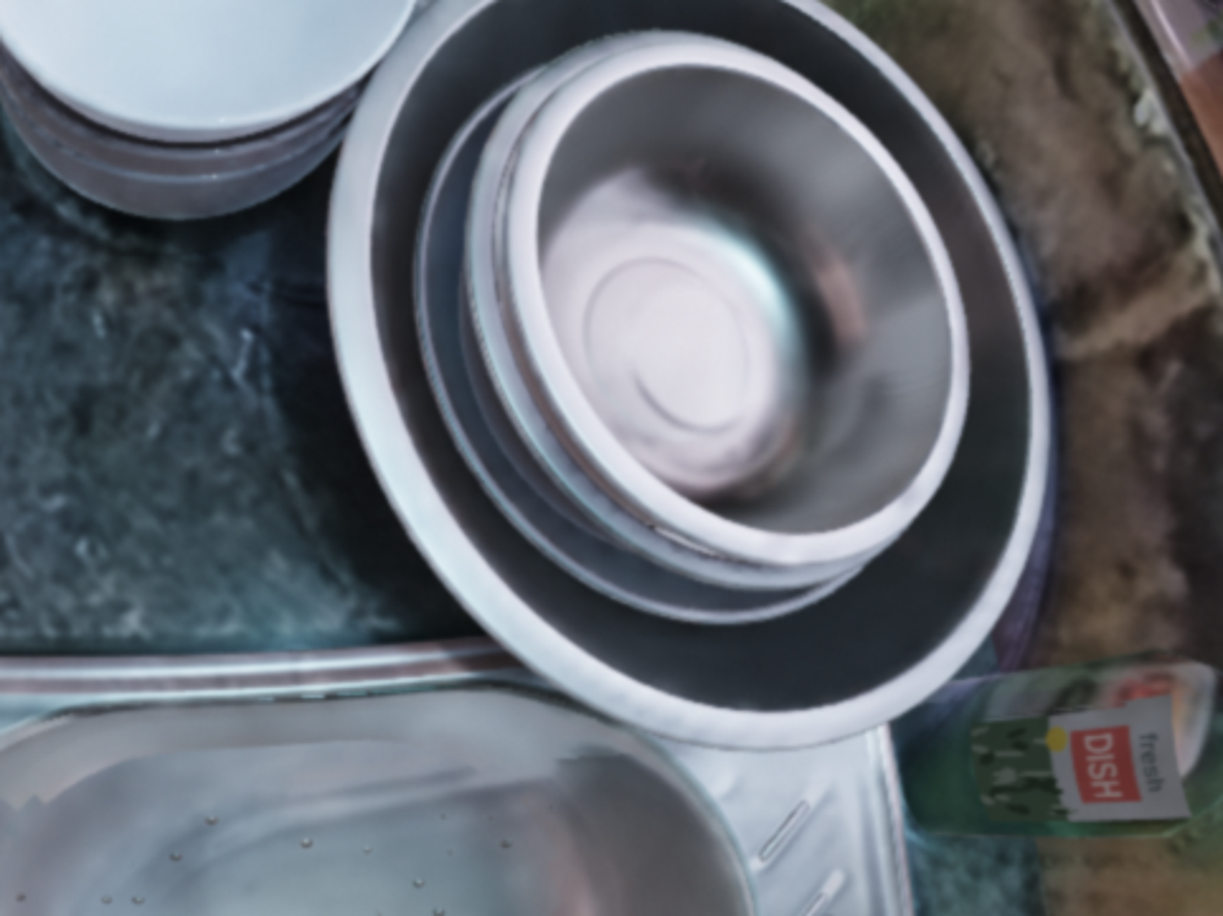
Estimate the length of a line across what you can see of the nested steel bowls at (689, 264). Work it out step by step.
True span ~ 17.0 cm
Opposite edges: (538, 113), (927, 502)
Span in the image = sqrt((927 - 538)**2 + (502 - 113)**2) = 550 px
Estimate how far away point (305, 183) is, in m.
0.345
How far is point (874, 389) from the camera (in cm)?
34.0
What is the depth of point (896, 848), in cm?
33.8
